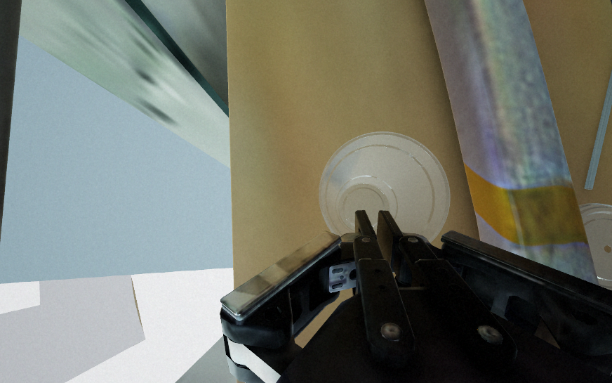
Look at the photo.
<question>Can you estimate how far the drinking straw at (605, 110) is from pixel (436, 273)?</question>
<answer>approx 355 millimetres</answer>
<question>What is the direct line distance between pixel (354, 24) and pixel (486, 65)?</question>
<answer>approx 166 millimetres</answer>
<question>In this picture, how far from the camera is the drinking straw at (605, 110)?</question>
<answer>The camera is 271 millimetres from the drinking straw at (605, 110).</answer>
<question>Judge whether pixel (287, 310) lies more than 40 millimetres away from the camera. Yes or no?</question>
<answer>yes</answer>
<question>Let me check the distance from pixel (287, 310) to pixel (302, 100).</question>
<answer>272 millimetres</answer>
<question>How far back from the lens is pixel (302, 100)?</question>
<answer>Its depth is about 310 millimetres.</answer>
